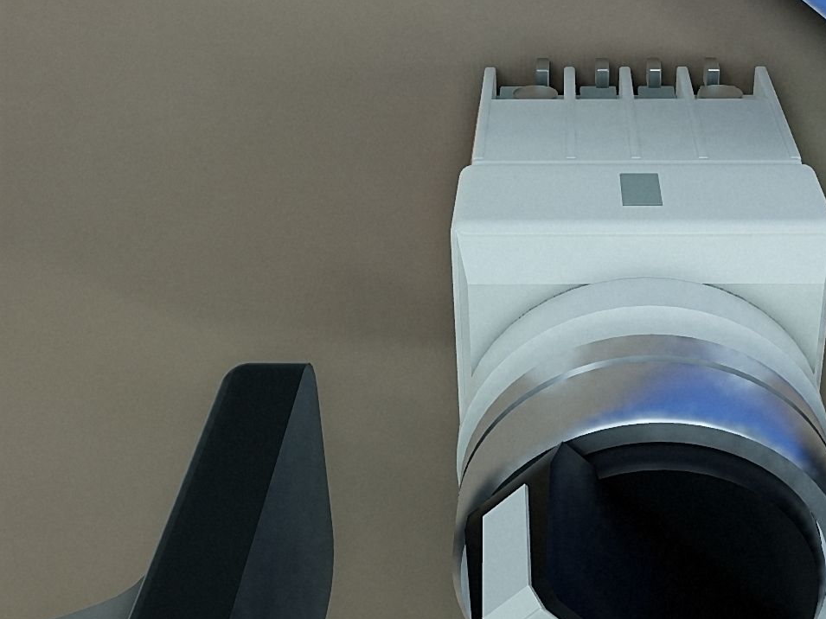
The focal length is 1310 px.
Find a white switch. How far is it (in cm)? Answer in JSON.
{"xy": [582, 545], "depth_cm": 7.9}
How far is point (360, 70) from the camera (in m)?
0.134
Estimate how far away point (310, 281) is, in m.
0.147
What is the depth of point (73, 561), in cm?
16.7
